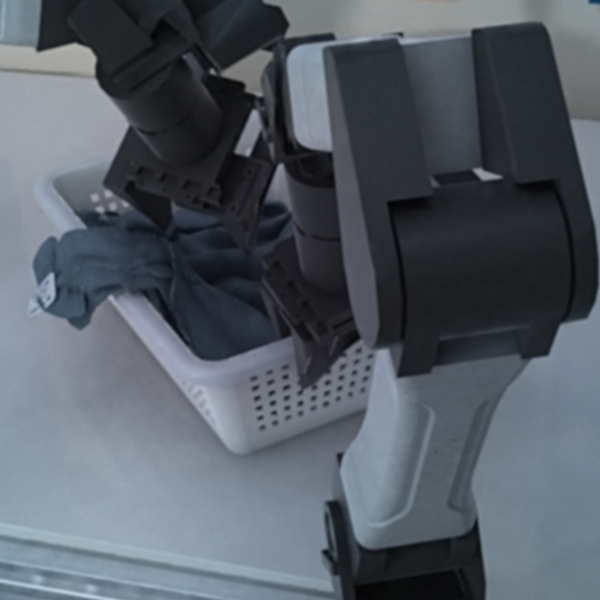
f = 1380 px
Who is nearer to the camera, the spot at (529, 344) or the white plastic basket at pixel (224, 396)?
Should be the spot at (529, 344).
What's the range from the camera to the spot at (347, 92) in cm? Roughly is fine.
55 cm from the camera.
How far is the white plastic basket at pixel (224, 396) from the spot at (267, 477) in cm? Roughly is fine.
I'd say 8 cm.
